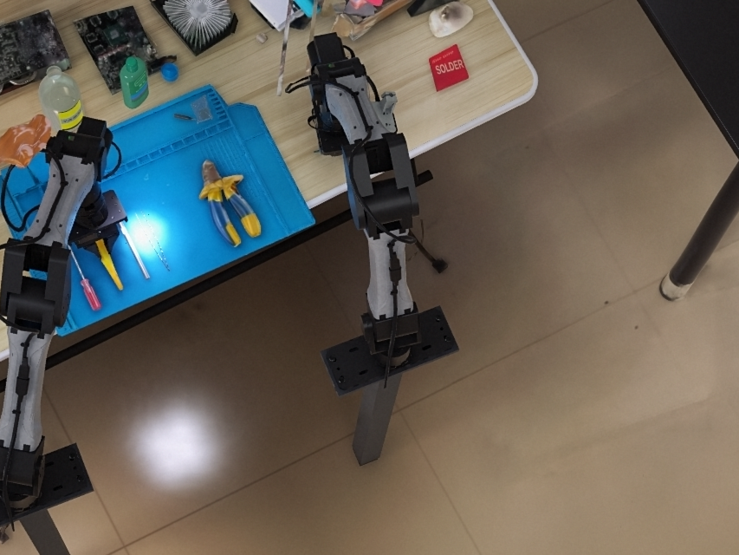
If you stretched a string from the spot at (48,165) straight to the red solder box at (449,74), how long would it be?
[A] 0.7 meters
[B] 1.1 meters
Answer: [A]
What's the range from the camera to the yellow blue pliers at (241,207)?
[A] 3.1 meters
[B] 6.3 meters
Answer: [A]
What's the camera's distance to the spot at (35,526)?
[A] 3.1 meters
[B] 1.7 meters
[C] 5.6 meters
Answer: [A]
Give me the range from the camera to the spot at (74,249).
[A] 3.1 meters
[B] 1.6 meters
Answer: [A]
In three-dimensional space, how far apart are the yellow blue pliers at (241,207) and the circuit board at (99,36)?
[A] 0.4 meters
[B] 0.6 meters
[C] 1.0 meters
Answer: [A]
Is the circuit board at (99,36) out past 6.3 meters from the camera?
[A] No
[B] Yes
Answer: [A]
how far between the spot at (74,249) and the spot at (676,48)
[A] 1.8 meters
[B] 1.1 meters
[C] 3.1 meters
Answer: [B]
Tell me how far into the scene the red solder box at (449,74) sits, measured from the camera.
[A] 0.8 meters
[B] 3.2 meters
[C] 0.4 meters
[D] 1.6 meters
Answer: [B]
